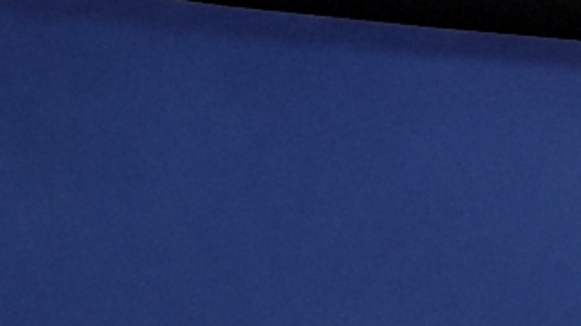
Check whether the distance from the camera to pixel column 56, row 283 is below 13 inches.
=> yes
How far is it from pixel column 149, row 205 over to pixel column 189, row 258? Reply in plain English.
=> Somewhere around 0.4 inches.
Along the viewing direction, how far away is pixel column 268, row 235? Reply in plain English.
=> That's 5.4 inches.
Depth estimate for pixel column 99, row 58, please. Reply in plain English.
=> I'd say 5.3 inches.
